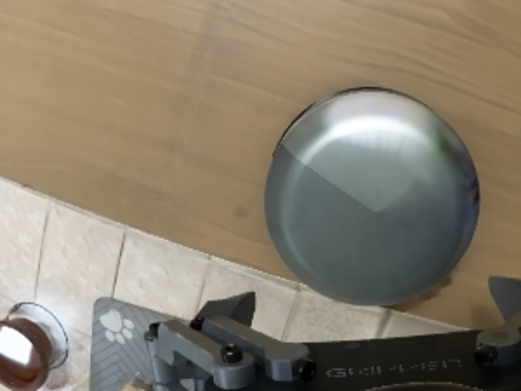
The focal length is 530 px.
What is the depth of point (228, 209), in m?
0.323
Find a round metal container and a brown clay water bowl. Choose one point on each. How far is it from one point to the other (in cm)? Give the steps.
Round metal container: pixel (405, 200), depth: about 25.8 cm
Brown clay water bowl: pixel (21, 355), depth: about 104.6 cm
Gap across the image: about 89.6 cm
Depth gap = 104.6 - 25.8 = 78.8 cm
Distance = sqrt(gap across the image^2 + depth gap^2) = sqrt(89.6^2 + 78.8^2) = 119.3 cm
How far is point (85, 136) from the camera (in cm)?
31.9
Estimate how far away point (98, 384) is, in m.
1.164
